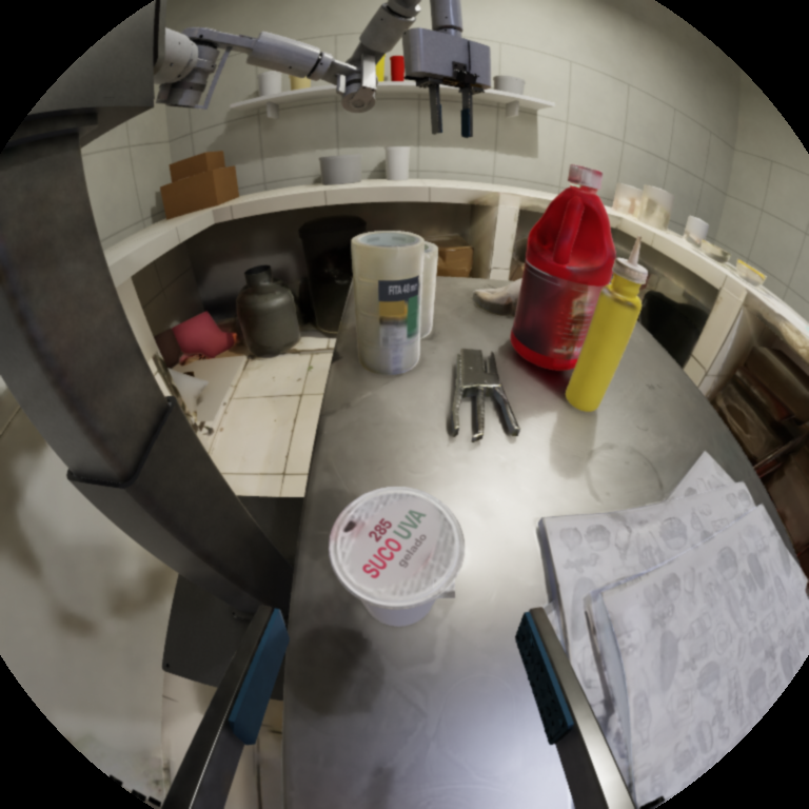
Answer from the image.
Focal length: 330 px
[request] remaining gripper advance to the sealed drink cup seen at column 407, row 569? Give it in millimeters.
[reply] 52 millimeters
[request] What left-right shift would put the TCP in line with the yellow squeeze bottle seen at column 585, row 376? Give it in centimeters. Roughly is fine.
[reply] right by 23 centimeters
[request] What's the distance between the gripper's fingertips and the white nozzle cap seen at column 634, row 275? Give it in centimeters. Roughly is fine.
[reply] 38 centimeters
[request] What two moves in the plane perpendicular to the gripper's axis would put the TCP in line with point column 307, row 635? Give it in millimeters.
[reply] left by 78 millimeters and down by 122 millimeters
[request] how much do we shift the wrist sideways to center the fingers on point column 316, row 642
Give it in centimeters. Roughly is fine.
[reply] left by 7 centimeters
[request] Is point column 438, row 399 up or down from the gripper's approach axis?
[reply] up
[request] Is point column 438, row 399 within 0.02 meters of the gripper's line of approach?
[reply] no
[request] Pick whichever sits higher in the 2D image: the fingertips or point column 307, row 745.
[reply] the fingertips
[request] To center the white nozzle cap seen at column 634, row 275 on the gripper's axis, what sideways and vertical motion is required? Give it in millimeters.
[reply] right by 249 millimeters and up by 187 millimeters
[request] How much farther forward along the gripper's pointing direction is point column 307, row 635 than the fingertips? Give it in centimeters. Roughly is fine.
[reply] 9 centimeters
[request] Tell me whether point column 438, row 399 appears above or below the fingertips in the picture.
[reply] above
